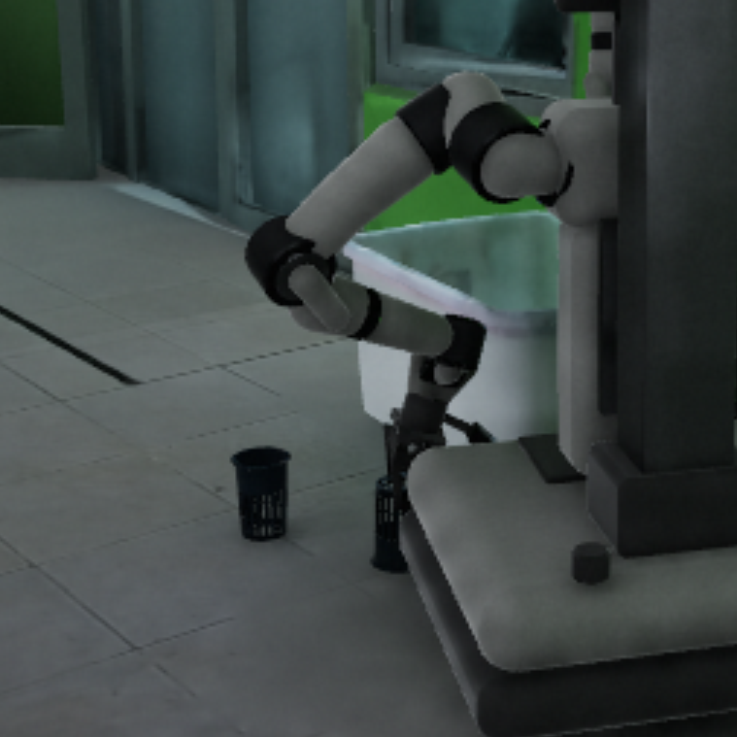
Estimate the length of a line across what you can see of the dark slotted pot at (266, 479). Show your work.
Actual size ≈ 13.0 cm
Opposite edges: (260, 446), (260, 541)
Size in the image = 541 − 446 = 95 px
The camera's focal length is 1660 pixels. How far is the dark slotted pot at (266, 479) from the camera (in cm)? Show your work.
Distance from the camera = focal length × actual size ÷ size in the image = 1660 × 13.0 ÷ 95 = 227.2 cm
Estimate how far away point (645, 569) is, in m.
1.69
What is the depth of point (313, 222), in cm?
182.7
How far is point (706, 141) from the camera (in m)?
1.65
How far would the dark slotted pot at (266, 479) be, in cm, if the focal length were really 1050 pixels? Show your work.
Distance from the camera = focal length × actual size ÷ size in the image = 1050 × 13.0 ÷ 95 = 143.7 cm
